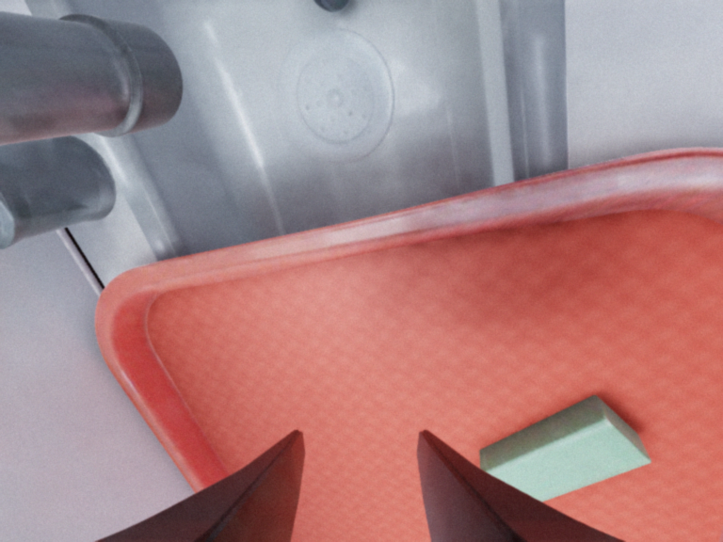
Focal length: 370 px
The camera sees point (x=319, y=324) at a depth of 0.171 metres.
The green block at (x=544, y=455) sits 0.157 metres from the camera.
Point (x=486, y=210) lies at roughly 0.117 metres from the camera.
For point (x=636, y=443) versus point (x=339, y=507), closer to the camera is point (x=636, y=443).
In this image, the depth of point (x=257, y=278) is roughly 0.168 metres.
